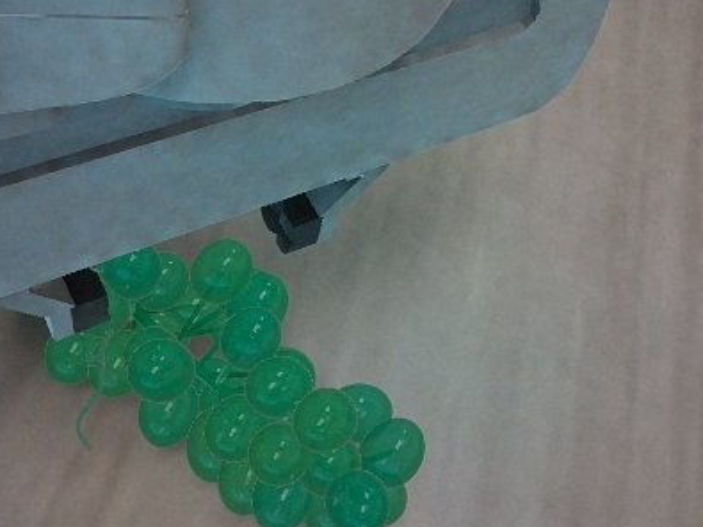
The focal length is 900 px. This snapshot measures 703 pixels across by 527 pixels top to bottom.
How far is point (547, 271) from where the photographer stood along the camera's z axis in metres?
0.349

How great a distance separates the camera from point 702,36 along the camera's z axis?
0.434m

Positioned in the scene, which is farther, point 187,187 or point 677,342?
point 677,342

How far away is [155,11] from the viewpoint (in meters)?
0.107

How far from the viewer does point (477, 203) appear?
36.0cm

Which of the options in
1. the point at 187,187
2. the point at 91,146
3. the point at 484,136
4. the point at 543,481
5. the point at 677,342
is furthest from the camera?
the point at 484,136

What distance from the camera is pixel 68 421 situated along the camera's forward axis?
29.0 cm

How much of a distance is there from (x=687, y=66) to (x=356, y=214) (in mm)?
190

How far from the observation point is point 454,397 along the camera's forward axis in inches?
12.42

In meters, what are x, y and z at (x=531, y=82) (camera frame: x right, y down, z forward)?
(0.044, -0.045, 0.219)

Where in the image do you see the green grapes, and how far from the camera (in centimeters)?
(278, 444), 22.6 centimeters

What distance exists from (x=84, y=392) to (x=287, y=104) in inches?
6.21

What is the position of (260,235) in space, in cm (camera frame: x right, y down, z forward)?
(-3.4, -1.0, 33.6)

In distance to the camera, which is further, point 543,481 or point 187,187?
point 543,481

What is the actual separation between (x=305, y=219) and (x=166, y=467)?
0.325 ft

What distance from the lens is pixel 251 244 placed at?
33.3cm

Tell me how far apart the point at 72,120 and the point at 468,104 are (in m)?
0.097

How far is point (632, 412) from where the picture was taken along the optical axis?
0.324 meters
